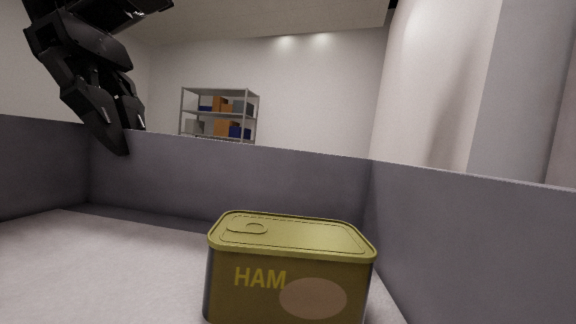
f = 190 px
3D dist the surface at (471, 136) to the surface at (34, 128) - 83.5 centimetres
3D dist the surface at (262, 277) to the surface at (362, 166) - 16.6 centimetres
3D dist the surface at (115, 215) to the surface at (154, 222) - 5.2 centimetres
distance camera to the surface at (220, 312) - 10.6 centimetres
the surface at (34, 128) observed depth - 19.8 centimetres
estimated depth of the surface at (471, 136) - 51.2 centimetres
the surface at (362, 166) camera range - 22.1 centimetres
